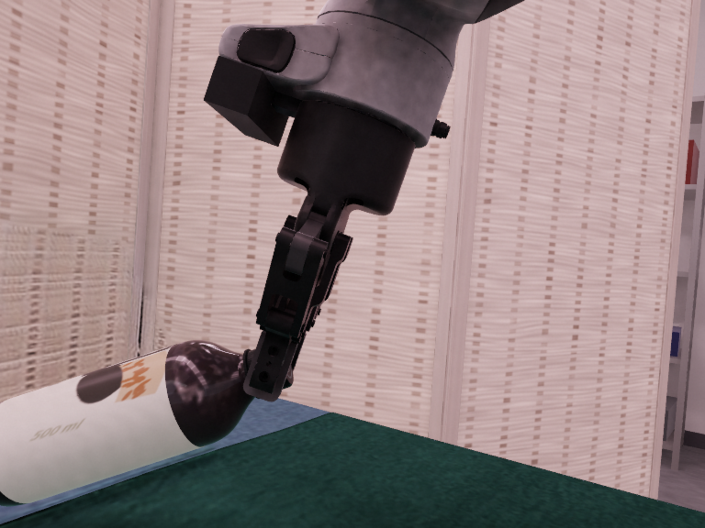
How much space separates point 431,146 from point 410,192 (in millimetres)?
72

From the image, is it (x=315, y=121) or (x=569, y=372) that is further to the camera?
(x=569, y=372)

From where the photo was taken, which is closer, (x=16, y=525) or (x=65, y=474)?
(x=65, y=474)

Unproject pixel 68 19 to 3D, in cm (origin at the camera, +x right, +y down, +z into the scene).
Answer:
(-36.8, -31.7, 72.5)

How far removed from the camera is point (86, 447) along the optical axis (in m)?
0.317

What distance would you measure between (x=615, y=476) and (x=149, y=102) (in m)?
1.011

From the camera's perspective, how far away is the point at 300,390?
2.751 ft

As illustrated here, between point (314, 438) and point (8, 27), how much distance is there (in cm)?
58.3

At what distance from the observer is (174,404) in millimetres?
314

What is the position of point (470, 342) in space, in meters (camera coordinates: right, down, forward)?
(0.173, 0.115, 0.795)

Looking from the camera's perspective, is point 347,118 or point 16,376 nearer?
point 347,118

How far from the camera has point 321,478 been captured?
493mm

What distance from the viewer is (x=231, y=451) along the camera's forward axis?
0.543 meters

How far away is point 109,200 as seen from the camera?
819 mm

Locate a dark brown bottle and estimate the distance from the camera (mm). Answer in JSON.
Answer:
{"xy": [166, 418], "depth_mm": 314}

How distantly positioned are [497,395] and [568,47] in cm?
55.4

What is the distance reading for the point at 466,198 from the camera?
775 millimetres

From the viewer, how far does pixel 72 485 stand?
1.088 ft
